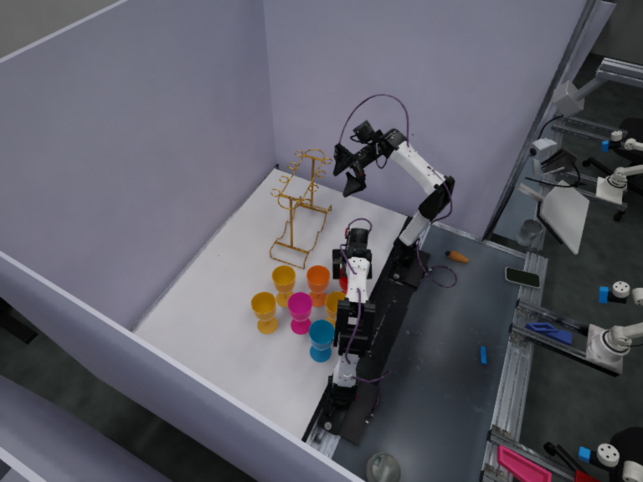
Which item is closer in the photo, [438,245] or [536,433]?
[438,245]

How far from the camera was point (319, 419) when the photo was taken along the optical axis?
1178mm

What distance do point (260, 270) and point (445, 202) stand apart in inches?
29.57

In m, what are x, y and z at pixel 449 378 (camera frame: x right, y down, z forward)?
(0.431, 0.464, 1.289)

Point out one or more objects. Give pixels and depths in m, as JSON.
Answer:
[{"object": "clear container", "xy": [532, 230], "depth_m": 1.653}, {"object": "pink wine glass", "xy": [300, 303], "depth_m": 1.334}, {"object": "blue wine glass", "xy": [317, 337], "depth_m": 1.282}, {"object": "yellow wine glass", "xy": [263, 309], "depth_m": 1.340}, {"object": "orange wine glass", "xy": [314, 279], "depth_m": 1.405}, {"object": "phone", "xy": [522, 278], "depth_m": 1.534}]

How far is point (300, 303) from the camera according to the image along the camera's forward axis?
4.376ft

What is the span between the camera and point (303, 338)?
1362 millimetres

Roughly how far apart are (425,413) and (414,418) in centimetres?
4.0

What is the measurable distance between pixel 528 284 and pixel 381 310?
1.999ft

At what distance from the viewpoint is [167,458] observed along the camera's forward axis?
5.858ft

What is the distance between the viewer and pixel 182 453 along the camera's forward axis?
5.904ft

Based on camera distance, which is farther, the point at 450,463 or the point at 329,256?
the point at 329,256

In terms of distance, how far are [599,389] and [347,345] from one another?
6.171 ft

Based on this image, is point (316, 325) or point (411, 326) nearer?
point (316, 325)

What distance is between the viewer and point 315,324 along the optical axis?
1.24 meters

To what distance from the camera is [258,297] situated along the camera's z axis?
4.254 feet

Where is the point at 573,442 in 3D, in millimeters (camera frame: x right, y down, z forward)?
(1229, 983, 1867)

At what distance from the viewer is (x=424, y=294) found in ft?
4.89
